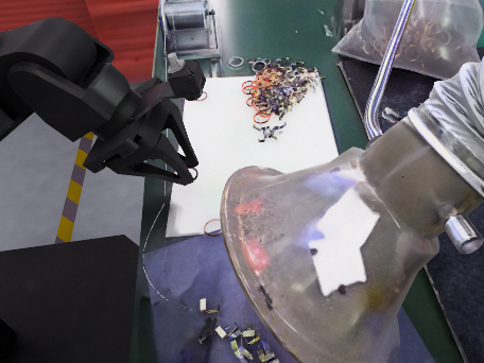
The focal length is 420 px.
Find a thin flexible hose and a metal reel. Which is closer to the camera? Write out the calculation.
Thin flexible hose: pixel (380, 83), depth ~ 44.2 cm
Metal reel: pixel (179, 18), depth ~ 69.0 cm
Comparison: 44.2 < 69.0
Closer to the camera: thin flexible hose
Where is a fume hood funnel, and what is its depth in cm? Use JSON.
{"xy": [333, 258], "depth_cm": 28.2}
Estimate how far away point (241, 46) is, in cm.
75.0
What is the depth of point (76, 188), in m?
1.575
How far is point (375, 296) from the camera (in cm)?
28.8
